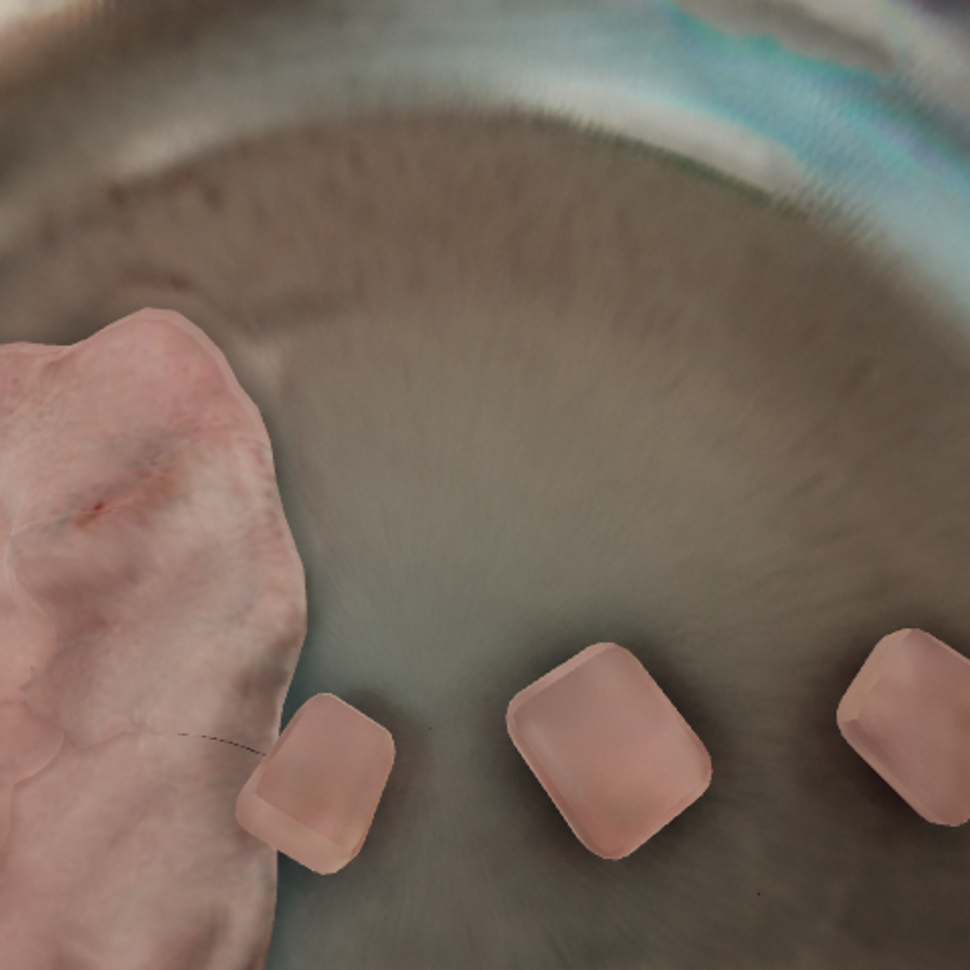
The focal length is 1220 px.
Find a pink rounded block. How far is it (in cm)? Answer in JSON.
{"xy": [621, 746], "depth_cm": 12.9}
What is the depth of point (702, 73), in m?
0.157
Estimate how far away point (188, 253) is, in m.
0.160
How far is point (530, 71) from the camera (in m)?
0.161
